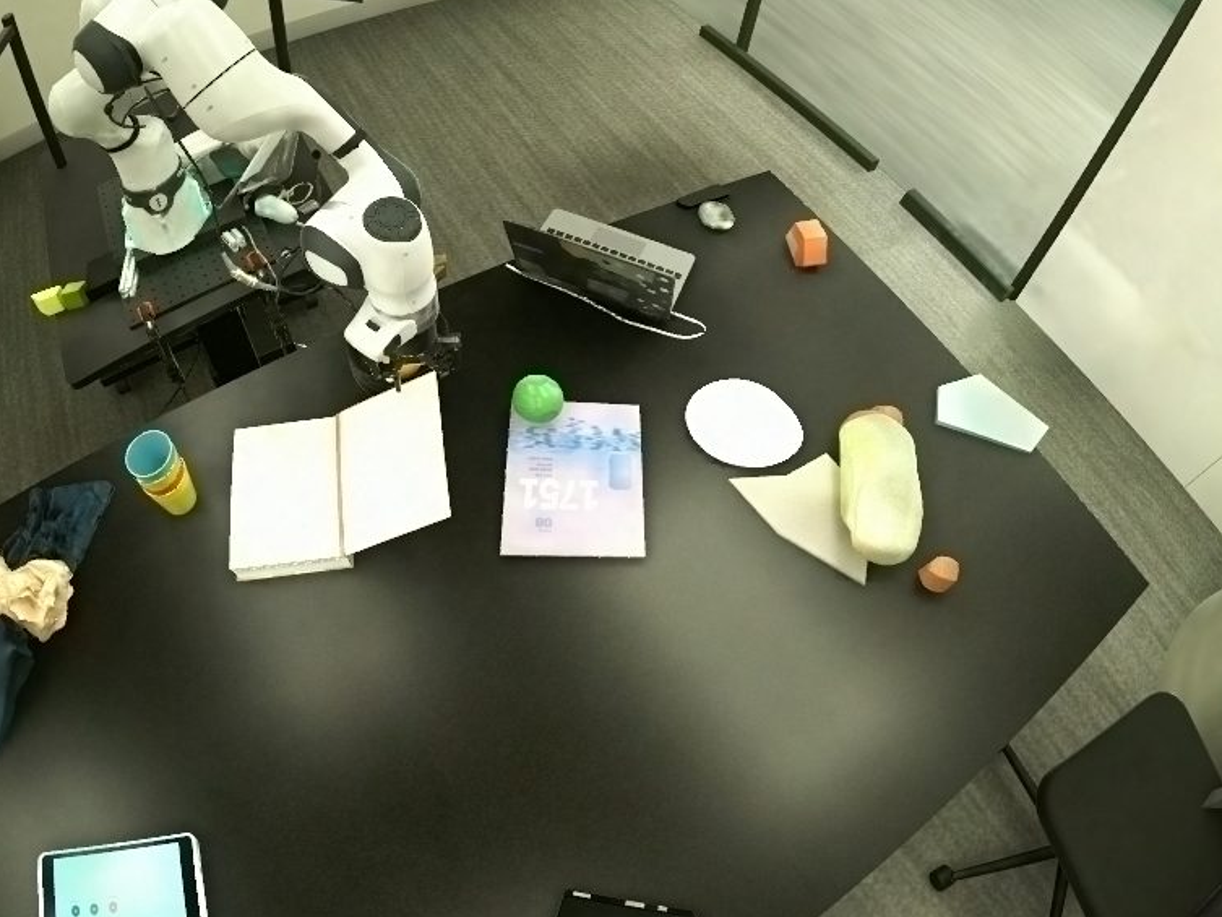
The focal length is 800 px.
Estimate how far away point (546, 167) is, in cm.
268.3
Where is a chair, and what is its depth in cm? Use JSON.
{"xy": [1169, 908], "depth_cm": 124.8}
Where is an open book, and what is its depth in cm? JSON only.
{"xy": [362, 487], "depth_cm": 108.8}
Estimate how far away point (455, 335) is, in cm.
107.8
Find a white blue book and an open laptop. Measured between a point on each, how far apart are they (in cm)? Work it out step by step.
White blue book: pixel (586, 486), depth: about 121.6 cm
Open laptop: pixel (586, 260), depth: about 128.2 cm
Difference across the image: about 36.8 cm
Depth difference = 128.2 - 121.6 = 6.6 cm
Total distance = sqrt(difference across the image^2 + depth difference^2) = sqrt(36.8^2 + 6.6^2) = 37.4 cm
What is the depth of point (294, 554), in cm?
104.1
